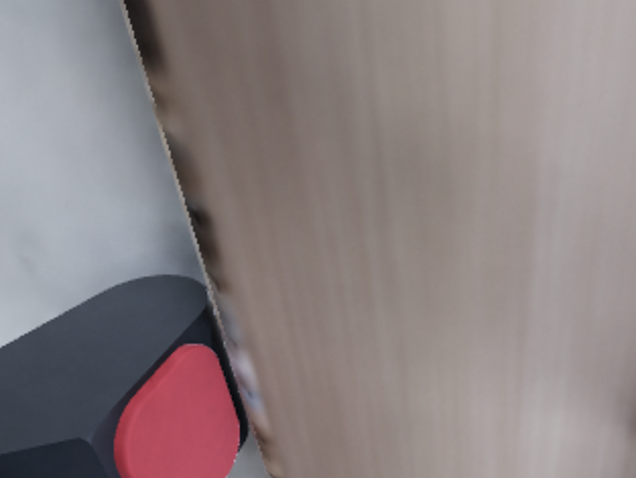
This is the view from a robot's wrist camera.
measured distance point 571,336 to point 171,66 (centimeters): 8
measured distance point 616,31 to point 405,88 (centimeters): 3
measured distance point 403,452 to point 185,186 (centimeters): 7
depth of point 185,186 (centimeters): 12
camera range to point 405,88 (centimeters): 10
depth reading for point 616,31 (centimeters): 9
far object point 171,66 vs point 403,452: point 403,452
